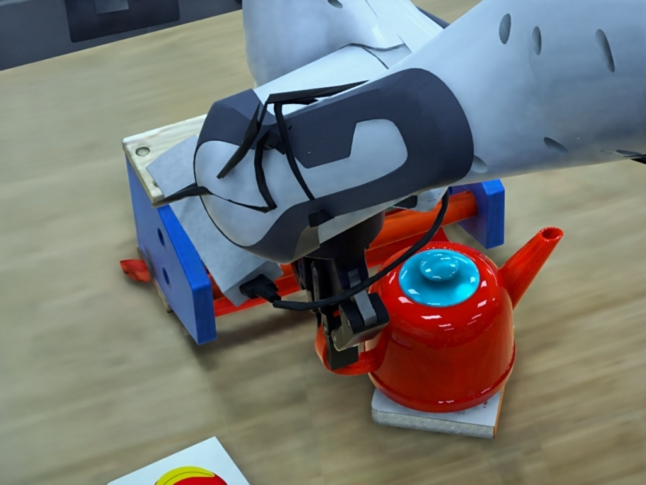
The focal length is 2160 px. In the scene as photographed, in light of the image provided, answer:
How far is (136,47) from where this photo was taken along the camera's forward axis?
6.115 feet

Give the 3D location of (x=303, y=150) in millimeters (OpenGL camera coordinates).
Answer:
(-10, 48, -1138)

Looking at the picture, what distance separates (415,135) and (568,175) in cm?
68.1

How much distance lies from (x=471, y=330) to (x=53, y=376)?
1.049 feet

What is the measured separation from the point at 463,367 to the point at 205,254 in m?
0.243

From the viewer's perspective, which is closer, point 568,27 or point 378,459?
point 568,27

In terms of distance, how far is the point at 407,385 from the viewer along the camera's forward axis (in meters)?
1.512

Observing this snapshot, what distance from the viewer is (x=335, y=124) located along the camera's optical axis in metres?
1.106

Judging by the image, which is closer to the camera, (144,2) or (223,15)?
(223,15)

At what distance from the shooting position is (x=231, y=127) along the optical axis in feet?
3.921

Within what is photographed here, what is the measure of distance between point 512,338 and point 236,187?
0.396m

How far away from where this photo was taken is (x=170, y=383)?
157.6 centimetres

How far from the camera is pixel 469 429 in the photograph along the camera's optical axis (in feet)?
4.998

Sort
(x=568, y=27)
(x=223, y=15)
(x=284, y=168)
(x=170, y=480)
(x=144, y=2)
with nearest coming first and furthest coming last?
(x=568, y=27) → (x=284, y=168) → (x=170, y=480) → (x=223, y=15) → (x=144, y=2)

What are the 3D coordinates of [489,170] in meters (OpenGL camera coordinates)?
(0.082, 0.036, -1.061)

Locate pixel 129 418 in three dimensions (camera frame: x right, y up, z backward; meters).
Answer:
(-0.140, -0.127, -1.553)

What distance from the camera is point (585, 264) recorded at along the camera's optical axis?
1.649 meters

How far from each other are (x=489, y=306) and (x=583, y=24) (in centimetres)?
54.5

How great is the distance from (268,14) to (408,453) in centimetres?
38.9

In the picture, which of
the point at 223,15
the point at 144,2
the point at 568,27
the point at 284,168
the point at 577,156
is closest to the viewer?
the point at 568,27

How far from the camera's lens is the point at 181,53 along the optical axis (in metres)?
1.855

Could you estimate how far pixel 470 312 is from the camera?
1.483 m

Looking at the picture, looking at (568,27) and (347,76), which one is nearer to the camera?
(568,27)
